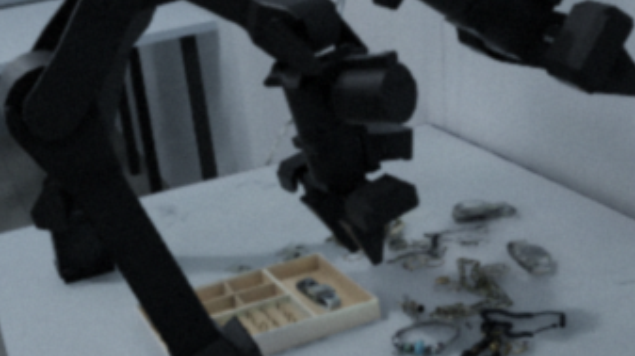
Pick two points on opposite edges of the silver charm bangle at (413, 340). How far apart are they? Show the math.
Real size ≈ 6.0 cm
Edges: (392, 340), (453, 340)
Size in pixels = 453 - 392 = 61 px
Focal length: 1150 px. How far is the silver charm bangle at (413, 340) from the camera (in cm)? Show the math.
Distance from the camera = focal length · real size / size in pixels = 1150 · 6.0 / 61 = 113.1 cm
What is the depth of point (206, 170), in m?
3.061
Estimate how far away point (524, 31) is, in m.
0.845
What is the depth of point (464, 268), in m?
1.275
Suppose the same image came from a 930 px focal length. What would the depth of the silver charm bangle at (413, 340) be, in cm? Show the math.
Distance from the camera = focal length · real size / size in pixels = 930 · 6.0 / 61 = 91.5 cm
